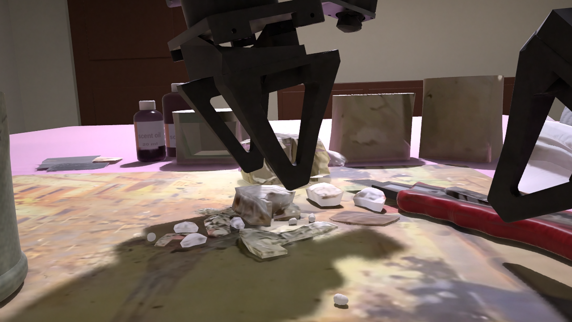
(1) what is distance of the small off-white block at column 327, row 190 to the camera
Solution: 287 millimetres
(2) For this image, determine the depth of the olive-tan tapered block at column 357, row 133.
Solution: 449 millimetres
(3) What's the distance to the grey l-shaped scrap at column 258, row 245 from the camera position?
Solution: 202 millimetres
